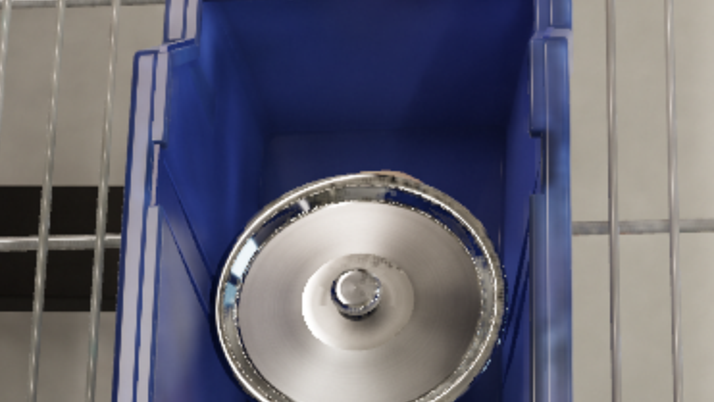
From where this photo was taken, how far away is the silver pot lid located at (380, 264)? 1.29 m
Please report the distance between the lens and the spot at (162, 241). 1.22 m
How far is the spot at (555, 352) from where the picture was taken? 1.18 m
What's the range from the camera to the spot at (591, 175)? 2.21 m
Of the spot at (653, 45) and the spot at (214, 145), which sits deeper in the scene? the spot at (653, 45)
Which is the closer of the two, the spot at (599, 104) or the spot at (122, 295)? the spot at (122, 295)
